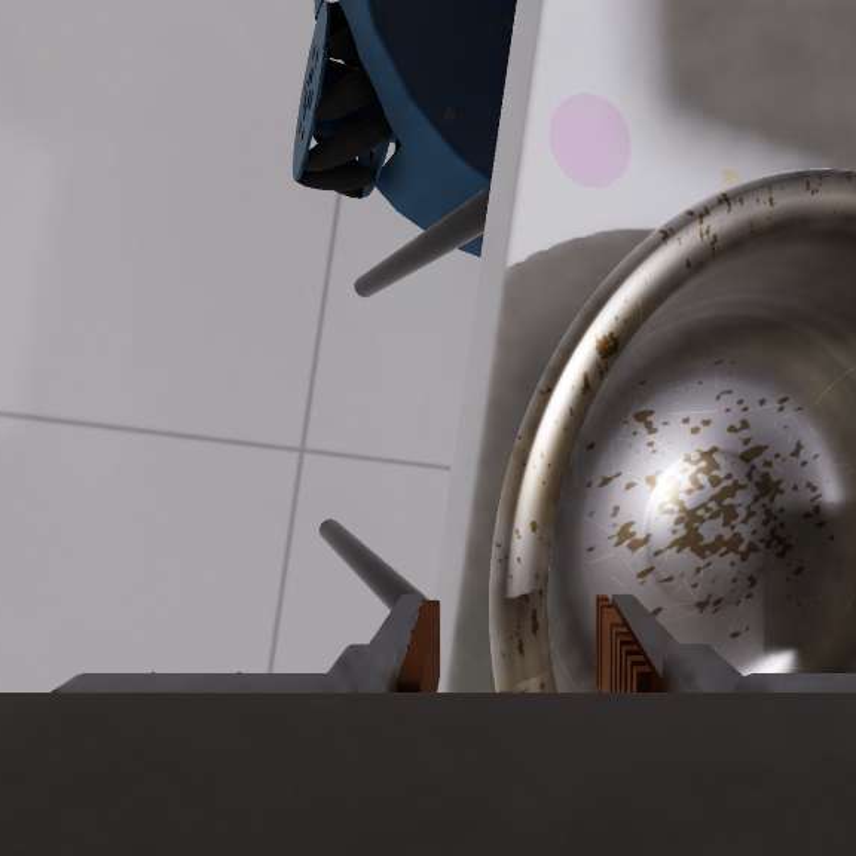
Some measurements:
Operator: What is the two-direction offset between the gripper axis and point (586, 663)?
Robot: Right: 0.9 inches, down: 1.2 inches
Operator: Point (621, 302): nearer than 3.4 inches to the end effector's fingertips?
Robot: Yes
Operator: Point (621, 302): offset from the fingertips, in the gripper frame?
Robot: Right: 0.8 inches, up: 2.5 inches, forward: 0.7 inches
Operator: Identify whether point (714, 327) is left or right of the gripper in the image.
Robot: Right
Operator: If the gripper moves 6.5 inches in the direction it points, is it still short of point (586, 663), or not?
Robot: No
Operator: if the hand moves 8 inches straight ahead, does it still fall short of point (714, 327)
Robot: No
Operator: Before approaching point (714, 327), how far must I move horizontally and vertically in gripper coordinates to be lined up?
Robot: Right: 2.4 inches, up: 2.5 inches
